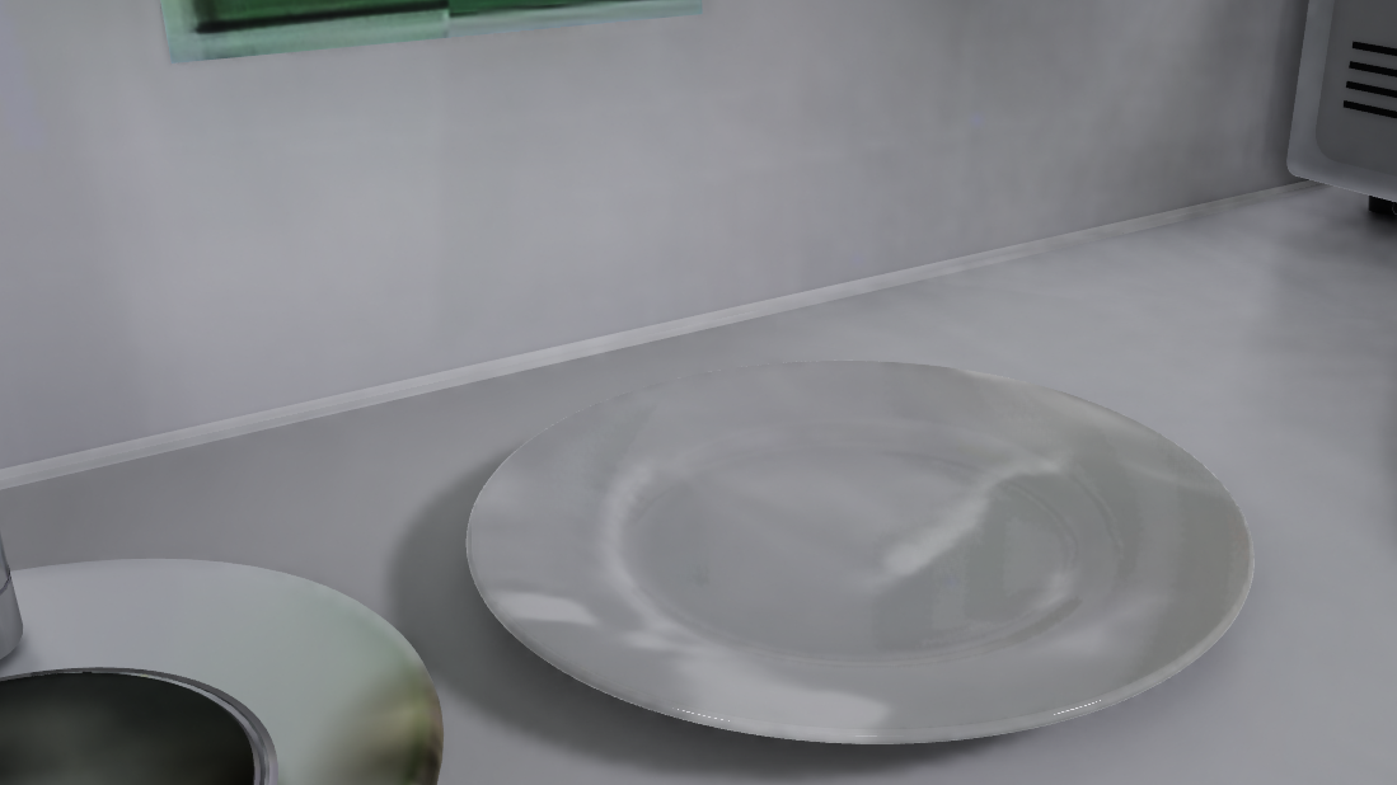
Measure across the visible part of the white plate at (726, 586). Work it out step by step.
Real span ≈ 22.8 cm
Edge pixels: (466, 552), (1253, 552)
Span in the image = 1253 - 466 = 787 px
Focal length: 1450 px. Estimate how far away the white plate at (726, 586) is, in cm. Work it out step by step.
Distance from the camera = focal length * real span / span in the image = 1450 * 22.8 / 787 = 42.0 cm
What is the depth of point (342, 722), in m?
0.376
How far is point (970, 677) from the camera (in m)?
0.370
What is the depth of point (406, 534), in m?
0.476
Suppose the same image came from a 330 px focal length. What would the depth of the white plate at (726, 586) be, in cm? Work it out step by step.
Distance from the camera = focal length * real span / span in the image = 330 * 22.8 / 787 = 9.6 cm
